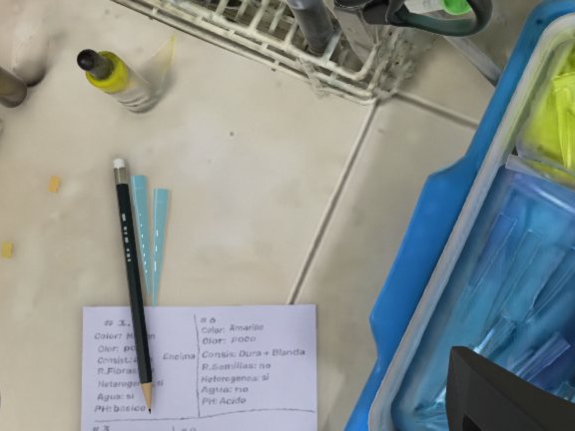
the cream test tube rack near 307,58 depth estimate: 43 centimeters
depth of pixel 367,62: 42 centimeters
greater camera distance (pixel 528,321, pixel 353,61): Pixel 353,61
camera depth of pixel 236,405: 49 centimeters
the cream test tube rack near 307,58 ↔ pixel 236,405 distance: 20 centimeters
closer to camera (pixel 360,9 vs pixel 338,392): Pixel 360,9
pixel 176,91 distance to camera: 52 centimeters
